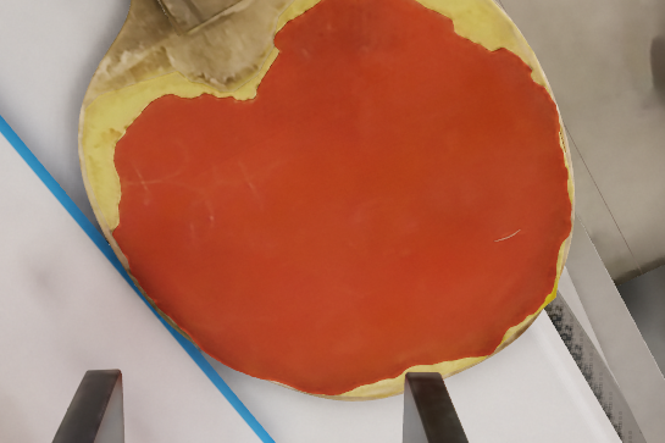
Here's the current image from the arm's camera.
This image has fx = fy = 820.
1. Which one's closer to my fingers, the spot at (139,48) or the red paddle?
red paddle
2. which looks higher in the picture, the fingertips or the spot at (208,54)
the spot at (208,54)
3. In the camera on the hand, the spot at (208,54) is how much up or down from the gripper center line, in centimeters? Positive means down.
-6
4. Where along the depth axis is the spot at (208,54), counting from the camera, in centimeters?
25
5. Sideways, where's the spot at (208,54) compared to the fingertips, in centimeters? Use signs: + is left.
+2
